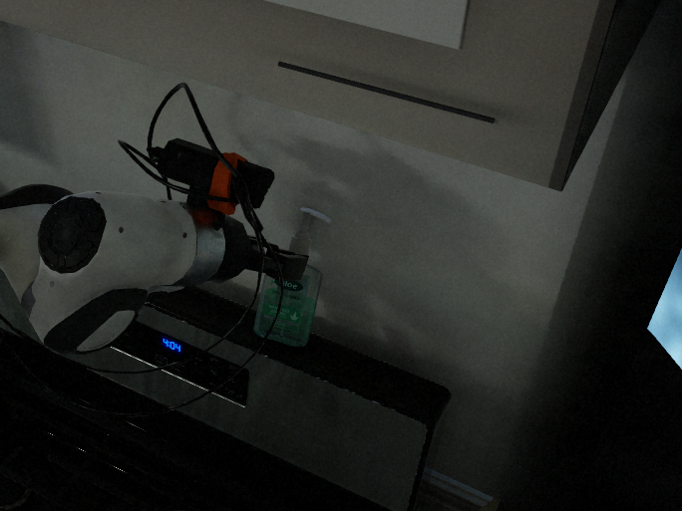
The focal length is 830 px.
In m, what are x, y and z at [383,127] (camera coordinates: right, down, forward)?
(0.027, -0.080, 0.521)

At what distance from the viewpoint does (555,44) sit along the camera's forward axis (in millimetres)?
440

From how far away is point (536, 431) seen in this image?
3.596 feet

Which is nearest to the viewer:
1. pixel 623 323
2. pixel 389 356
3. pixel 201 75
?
pixel 201 75

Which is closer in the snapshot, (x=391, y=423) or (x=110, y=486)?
(x=391, y=423)

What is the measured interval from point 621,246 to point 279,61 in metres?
0.495

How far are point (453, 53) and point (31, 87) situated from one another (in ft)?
2.848

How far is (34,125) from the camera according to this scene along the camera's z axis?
3.967ft

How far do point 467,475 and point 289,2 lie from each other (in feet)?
2.908

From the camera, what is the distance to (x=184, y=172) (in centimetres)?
86.8

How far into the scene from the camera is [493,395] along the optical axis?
1.095 m

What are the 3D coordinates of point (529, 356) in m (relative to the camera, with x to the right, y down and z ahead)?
(0.230, 0.123, 1.025)

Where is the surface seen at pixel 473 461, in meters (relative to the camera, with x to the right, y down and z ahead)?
(0.187, 0.293, 1.191)

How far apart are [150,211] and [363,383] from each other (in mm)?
396

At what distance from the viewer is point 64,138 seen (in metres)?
1.196

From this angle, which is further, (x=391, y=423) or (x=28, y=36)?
(x=28, y=36)

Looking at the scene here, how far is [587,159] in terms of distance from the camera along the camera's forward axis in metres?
0.837

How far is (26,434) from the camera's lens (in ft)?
4.286

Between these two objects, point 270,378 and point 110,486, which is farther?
point 110,486

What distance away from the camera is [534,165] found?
0.487 metres

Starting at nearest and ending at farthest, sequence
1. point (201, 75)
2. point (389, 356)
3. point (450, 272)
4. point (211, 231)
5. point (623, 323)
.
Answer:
point (201, 75) → point (211, 231) → point (623, 323) → point (450, 272) → point (389, 356)

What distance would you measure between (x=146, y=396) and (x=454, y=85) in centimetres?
85.9

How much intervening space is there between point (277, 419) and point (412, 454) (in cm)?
18.9
